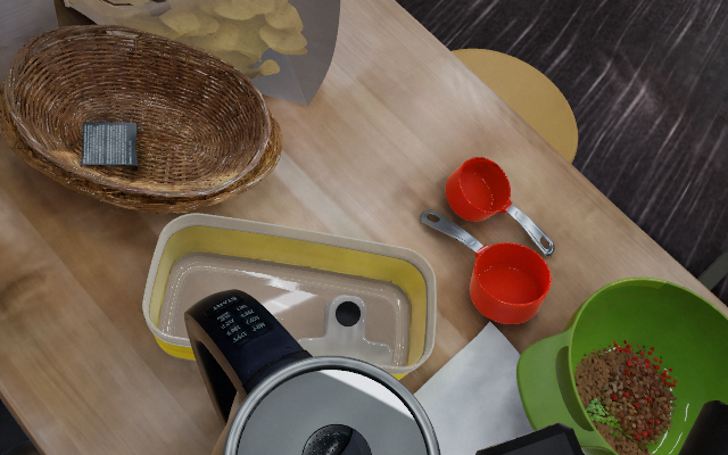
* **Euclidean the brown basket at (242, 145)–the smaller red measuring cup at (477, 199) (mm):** 250
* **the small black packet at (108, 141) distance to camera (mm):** 642
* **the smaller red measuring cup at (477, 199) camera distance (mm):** 747
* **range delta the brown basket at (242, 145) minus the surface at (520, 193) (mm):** -103
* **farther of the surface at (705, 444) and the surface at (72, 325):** surface at (72, 325)
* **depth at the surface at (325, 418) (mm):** 382
